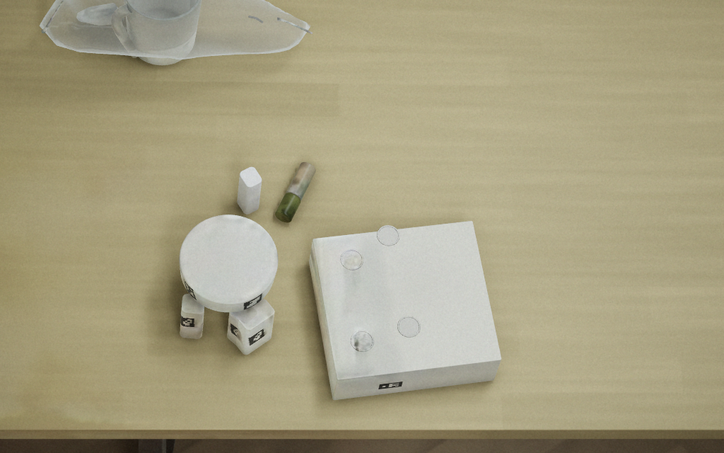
The Euclidean distance from the surface at (721, 415) to the surface at (410, 146) measures 0.46 m.
Measured in 3D, the distance from the surface at (689, 383) to the glue stick at pixel (299, 182) is 0.48 m.
The scene depth at the white box at pixel (379, 284) is 2.51 m.
